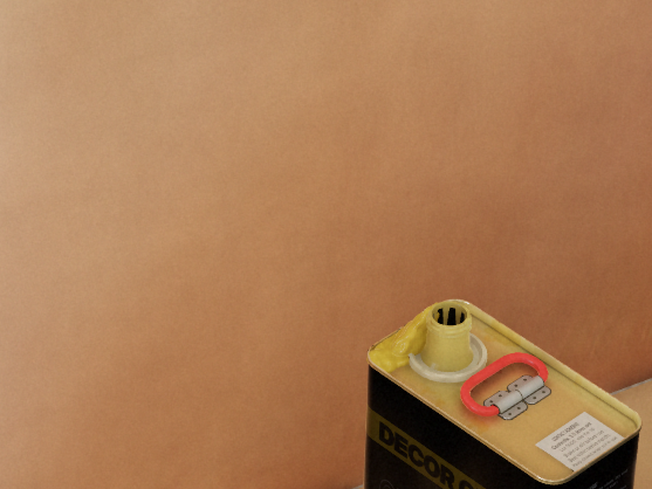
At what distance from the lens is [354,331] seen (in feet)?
7.86

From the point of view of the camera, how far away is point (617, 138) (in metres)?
2.42

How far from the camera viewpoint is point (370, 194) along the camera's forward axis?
232.7 centimetres

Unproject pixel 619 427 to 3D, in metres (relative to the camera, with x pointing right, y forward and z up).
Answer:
(0.178, 2.172, -0.111)

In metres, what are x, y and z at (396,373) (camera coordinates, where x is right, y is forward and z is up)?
(0.043, 2.206, -0.080)

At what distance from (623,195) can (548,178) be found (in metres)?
0.07

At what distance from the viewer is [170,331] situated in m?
2.31

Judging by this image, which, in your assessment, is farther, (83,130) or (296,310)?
(296,310)

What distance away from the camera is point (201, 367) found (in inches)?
92.13

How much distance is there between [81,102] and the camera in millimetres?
2152

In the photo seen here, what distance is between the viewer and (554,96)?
236.2 cm

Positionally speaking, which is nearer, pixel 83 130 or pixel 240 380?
pixel 83 130

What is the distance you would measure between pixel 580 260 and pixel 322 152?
0.27 meters

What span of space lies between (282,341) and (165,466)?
115mm

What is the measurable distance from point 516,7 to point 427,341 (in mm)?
237

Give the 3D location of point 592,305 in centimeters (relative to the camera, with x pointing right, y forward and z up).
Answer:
(18.7, 250.6, -4.3)

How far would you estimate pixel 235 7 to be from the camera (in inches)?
85.50

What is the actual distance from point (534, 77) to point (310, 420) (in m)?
0.28

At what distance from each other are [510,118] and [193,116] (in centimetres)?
25.1

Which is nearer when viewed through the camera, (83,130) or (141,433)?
(83,130)

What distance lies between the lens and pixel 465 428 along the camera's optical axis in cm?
216.0
